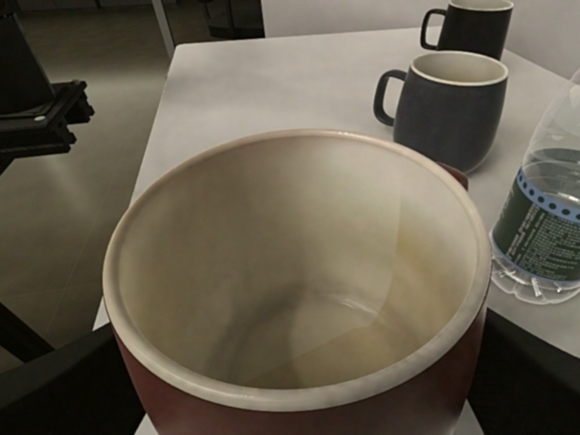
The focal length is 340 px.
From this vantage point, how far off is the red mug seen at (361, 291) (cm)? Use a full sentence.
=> The red mug seen at (361, 291) sits 14.7 cm from the camera.
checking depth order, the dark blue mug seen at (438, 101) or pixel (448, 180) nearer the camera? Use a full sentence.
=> In the depth comparison of the dark blue mug seen at (438, 101) and pixel (448, 180), the closer one is pixel (448, 180).
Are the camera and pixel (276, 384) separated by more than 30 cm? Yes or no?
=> no
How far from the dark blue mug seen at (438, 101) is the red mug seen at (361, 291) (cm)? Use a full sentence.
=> The red mug seen at (361, 291) and the dark blue mug seen at (438, 101) are 18.5 cm apart.
